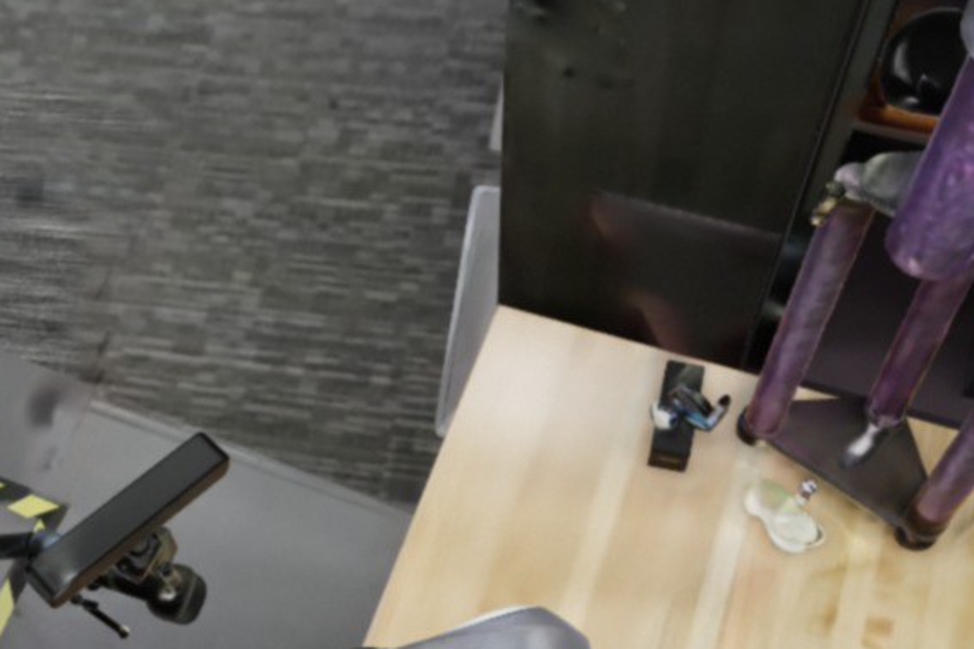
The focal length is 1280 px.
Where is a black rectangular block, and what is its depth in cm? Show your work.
Position in the image: (677, 387)
Edge pixels: (666, 469), (704, 368)
Apparent size = √((704 - 666)² + (469 - 368)²) = 108 px
True size ≈ 12.2 cm
Distance = focal length · true size / apparent size = 1280 · 12.2 / 108 = 144.6 cm
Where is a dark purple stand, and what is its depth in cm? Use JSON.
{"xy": [937, 224], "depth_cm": 93.8}
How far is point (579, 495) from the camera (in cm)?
140.1
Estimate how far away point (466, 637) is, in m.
0.795
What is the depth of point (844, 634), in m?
1.296
